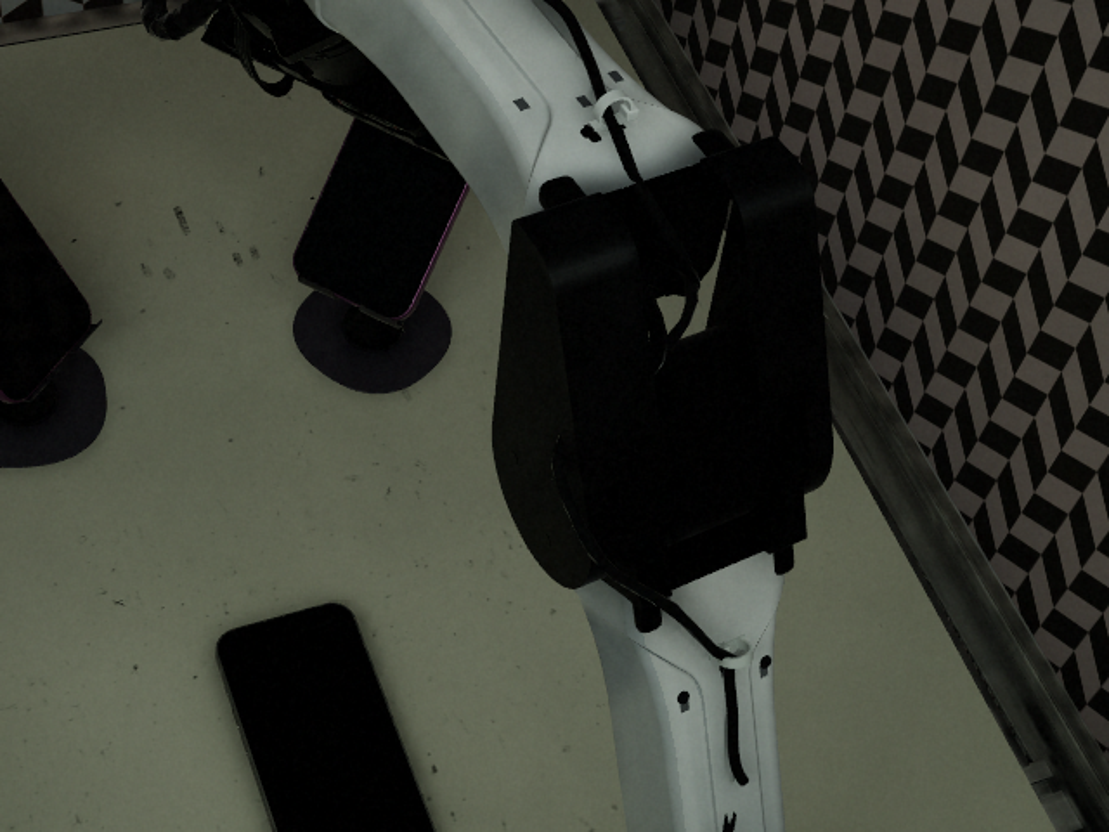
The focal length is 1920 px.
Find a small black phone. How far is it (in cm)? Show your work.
Pixel: (321, 761)
Endpoints: (247, 758), (391, 711)
Span in pixels = sqrt((391 - 247)^2 + (758 - 711)^2) = 151 px
True span: about 7.2 cm
Depth = focal length * true span / span in pixels = 1920 * 7.2 / 151 = 91.5 cm
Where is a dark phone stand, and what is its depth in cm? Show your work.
Pixel: (401, 354)
Endpoints: (293, 330), (448, 347)
Span in pixels = sqrt((448 - 293)^2 + (347 - 330)^2) = 156 px
True span: about 8.6 cm
Depth = focal length * true span / span in pixels = 1920 * 8.6 / 156 = 105.8 cm
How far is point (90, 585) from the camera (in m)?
0.95
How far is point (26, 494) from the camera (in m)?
0.98
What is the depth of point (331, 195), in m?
1.01
